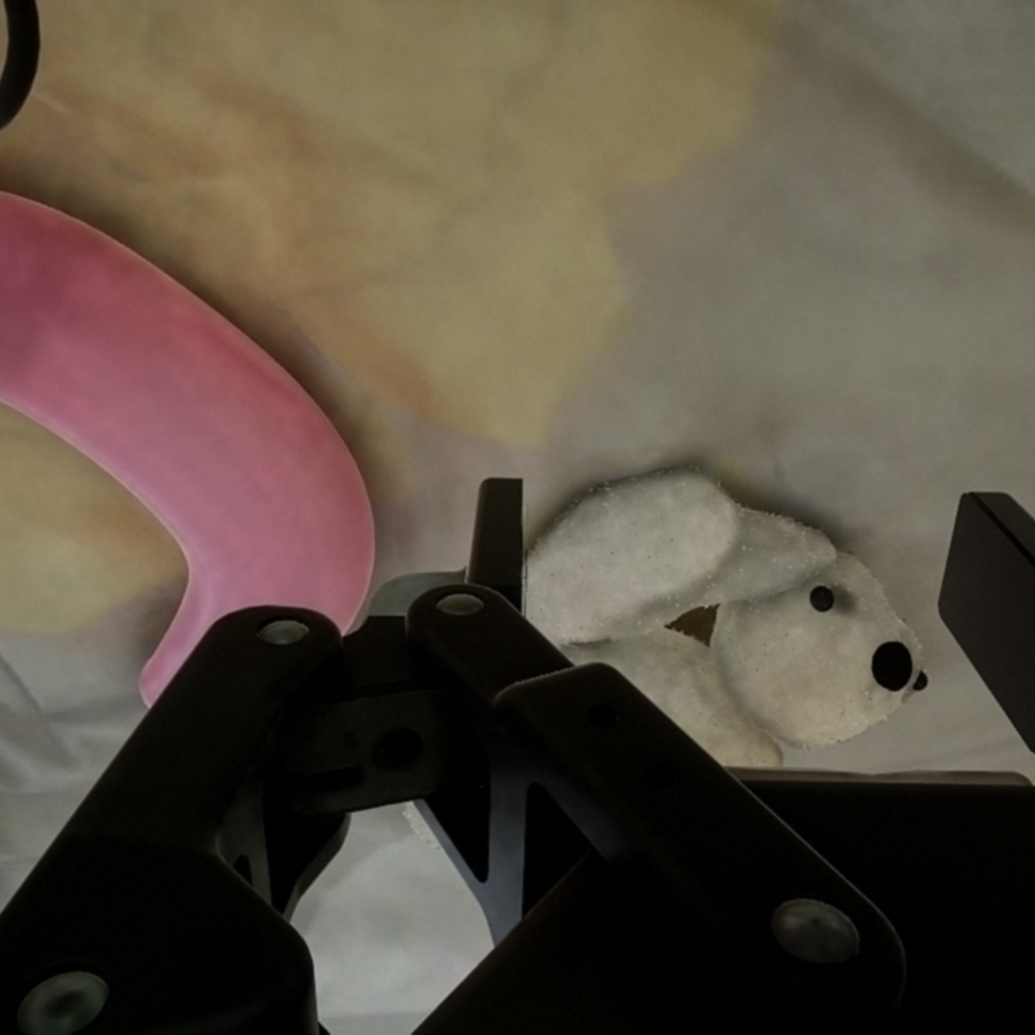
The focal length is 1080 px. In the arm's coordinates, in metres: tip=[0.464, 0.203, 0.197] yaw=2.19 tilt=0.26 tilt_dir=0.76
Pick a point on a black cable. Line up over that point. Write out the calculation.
Black cable: at (0, 107)
Where the gripper would land: (648, 205)
Error right in the picture ≈ -0.107 m
Error up in the picture ≈ 0.054 m
Picture right, in the arm's axes = (cos(yaw), sin(yaw)) = (cos(2.19), sin(2.19)) = (-0.580, 0.814)
Picture up, in the arm's axes = (-sin(yaw), cos(yaw)) = (-0.814, -0.580)
Move = error right * picture right + error up * picture up = -0.107 * (-0.580, 0.814) + 0.054 * (-0.814, -0.580) = (0.018, -0.118) m
Goal = tip + move = (0.464, 0.203) + (0.018, -0.118) = (0.482, 0.085) m
Length of the move = sqrt(0.018^2 + (-0.118)^2) = 0.119 m
Lined up already (within 0.02 m)? 0.119 >= 0.02, so no
